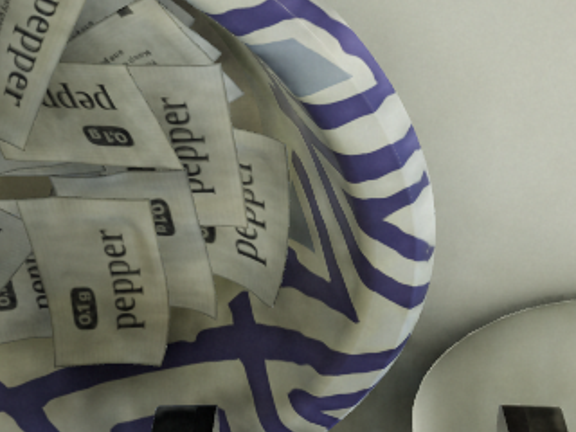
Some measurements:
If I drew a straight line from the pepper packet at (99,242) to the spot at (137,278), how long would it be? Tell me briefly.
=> 1.1 cm
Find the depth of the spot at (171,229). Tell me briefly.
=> Looks like 22.7 cm.
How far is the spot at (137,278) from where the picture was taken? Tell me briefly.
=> Maybe 23.5 cm.
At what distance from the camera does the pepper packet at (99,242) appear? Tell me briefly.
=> Looks like 23.0 cm.
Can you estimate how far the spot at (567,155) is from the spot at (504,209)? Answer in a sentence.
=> I get 1.7 cm.
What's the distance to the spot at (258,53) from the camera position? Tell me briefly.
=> 16.4 cm from the camera.
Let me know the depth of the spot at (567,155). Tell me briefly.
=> 22.2 cm, roughly.
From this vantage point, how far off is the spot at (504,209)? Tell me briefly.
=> Close to 23.2 cm.
